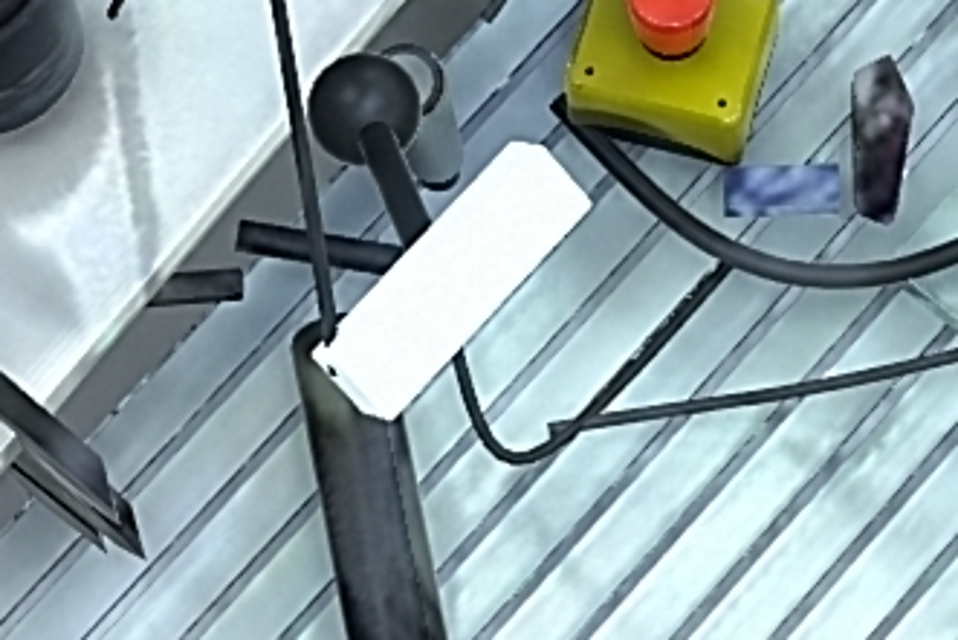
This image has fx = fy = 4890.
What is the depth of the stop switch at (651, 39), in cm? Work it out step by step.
Actual span: about 7.9 cm
Endpoints: (582, 20), (766, 72)
Span in the image = sqrt((766 - 582)^2 + (72 - 20)^2) = 191 px
Depth = focal length * actual span / span in the image = 4890 * 7.9 / 191 = 202.3 cm
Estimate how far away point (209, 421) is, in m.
2.00
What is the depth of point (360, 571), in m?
1.93
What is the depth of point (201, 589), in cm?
197.1
